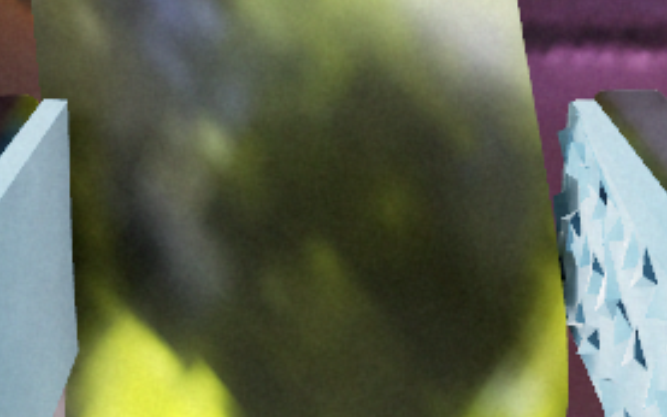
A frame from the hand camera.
[request] What's the length of the vector from the point at (352,326) to the point at (326,56) in inches? Tell me briefly.
[reply] About 0.9 inches.
[request] Find the depth of the point at (381,153). (in inches) Tell me briefly.
[reply] Approximately 3.5 inches.
[request] Camera distance of the point at (352,326) in inches? Tell me briefly.
[reply] Around 3.6 inches.
[request] I need the actual distance from the point at (155,49) to the point at (109,100), not the on-screen one. (in inches) Tell me briefly.
[reply] They're about 0.2 inches apart.
[request] what is distance of the point at (326,56) to the camera
(in inches) Tell me briefly.
[reply] Roughly 3.5 inches.
